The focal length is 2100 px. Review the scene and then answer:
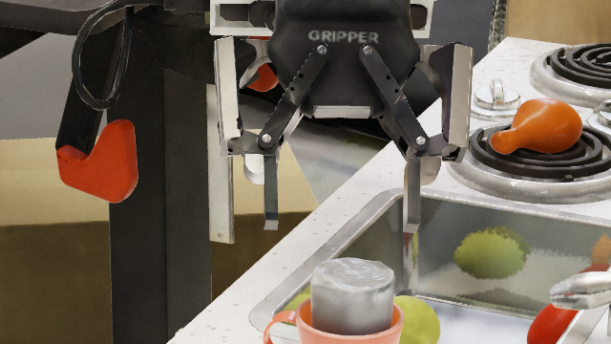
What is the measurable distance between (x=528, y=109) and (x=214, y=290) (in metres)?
0.62

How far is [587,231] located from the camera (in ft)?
4.44

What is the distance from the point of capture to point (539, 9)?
1.71 m

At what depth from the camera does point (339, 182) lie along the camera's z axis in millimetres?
2950

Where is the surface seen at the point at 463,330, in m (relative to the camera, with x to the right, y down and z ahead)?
(0.102, 0.102, 1.360)

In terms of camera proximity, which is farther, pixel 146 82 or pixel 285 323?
pixel 146 82

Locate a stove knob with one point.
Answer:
[502, 96]

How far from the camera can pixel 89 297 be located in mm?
1964

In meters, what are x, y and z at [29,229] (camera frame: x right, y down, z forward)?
(-0.254, 0.053, 1.929)

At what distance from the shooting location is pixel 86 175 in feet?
4.84

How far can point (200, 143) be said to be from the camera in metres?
1.64

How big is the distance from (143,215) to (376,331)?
1.727ft

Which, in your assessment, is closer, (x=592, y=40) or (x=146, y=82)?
(x=146, y=82)

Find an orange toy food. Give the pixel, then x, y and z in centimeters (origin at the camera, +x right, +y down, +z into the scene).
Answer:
(554, 120), at (16.8, -3.5, 142.0)

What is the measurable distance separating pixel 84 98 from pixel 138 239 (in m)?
0.42

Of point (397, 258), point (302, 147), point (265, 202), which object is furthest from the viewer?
point (302, 147)

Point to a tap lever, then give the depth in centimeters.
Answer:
[571, 289], 118.5 centimeters

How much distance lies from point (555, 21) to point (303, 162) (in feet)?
4.37

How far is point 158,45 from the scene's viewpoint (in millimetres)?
1430

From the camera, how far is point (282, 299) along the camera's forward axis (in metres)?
1.23
